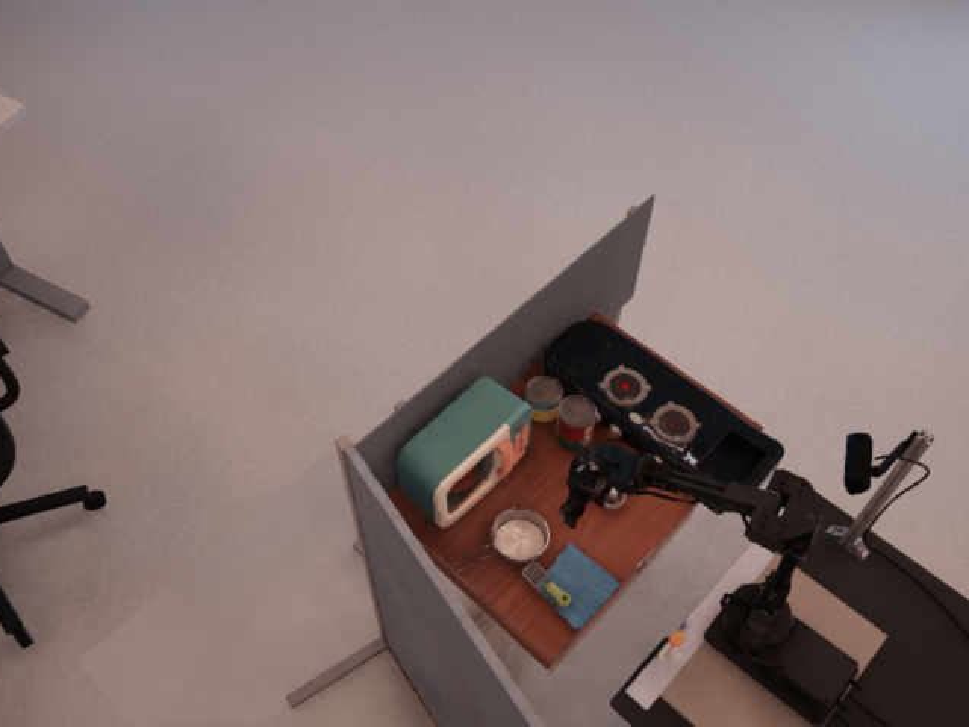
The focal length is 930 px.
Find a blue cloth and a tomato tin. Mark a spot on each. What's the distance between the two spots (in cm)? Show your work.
Blue cloth: pixel (586, 576), depth ≈ 151.8 cm
Tomato tin: pixel (580, 412), depth ≈ 162.7 cm
Gap across the image ≈ 26.0 cm
Depth gap = 162.7 − 151.8 = 10.9 cm
Distance = √(gap across the image² + depth gap²) = √(26.0² + 10.9²) = 28.2 cm
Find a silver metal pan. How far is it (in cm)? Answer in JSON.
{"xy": [512, 529], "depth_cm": 157.7}
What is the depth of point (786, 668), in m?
1.374
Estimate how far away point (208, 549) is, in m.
2.342
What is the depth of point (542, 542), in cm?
156.2
